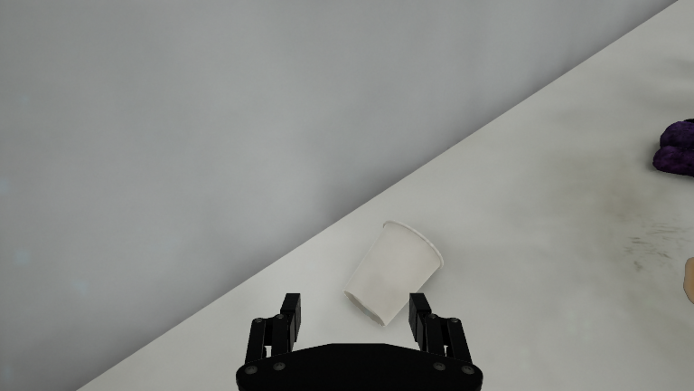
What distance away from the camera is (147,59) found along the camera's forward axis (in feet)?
0.93

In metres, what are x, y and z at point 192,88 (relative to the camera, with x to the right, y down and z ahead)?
(-0.136, -0.094, 0.310)

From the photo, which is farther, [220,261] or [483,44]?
[483,44]

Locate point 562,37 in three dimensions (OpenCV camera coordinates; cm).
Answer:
(34.7, -25.4, 56.6)

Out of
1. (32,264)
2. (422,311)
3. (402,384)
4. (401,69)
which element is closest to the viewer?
(402,384)

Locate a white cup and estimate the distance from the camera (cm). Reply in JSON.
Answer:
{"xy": [393, 253], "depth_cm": 32.3}

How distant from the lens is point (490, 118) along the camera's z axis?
22.19 inches

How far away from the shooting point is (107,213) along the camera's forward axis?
321mm

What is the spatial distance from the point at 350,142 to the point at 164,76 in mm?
212

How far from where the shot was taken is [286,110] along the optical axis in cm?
36.9

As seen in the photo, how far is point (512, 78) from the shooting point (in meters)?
0.55

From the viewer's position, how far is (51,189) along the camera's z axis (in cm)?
28.9

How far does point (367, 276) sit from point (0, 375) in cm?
36.6

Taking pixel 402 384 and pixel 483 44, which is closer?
pixel 402 384

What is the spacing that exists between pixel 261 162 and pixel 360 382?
293mm

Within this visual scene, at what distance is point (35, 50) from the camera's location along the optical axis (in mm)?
245

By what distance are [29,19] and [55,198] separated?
137 millimetres

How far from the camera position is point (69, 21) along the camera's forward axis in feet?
0.81
